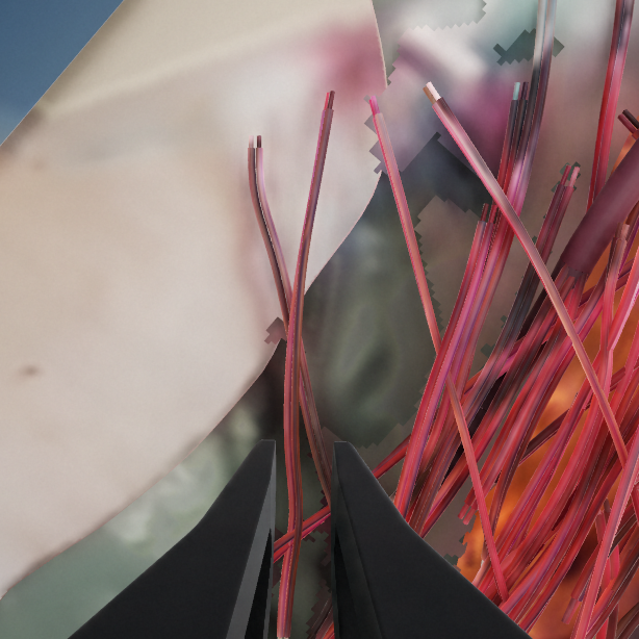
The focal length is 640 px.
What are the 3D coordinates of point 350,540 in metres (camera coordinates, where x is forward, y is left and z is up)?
(0.083, -0.004, -0.029)

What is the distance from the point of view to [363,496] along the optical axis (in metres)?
0.090

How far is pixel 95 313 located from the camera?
13.3cm

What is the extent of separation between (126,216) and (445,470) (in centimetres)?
8.3

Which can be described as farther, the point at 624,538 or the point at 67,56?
the point at 624,538

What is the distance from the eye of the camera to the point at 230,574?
0.069 meters

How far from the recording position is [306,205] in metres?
0.131

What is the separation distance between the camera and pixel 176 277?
0.436 ft

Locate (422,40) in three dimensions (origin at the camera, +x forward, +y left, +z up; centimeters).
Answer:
(12.7, -2.0, 5.5)

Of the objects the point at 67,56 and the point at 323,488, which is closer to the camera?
the point at 67,56

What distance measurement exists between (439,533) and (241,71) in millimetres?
106

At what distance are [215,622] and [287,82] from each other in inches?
4.00

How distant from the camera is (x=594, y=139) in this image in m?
0.131

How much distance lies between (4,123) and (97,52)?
0.024 meters

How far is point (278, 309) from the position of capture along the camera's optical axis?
0.134 metres

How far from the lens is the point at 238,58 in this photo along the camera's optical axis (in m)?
0.127

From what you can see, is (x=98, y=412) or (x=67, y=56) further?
(x=98, y=412)
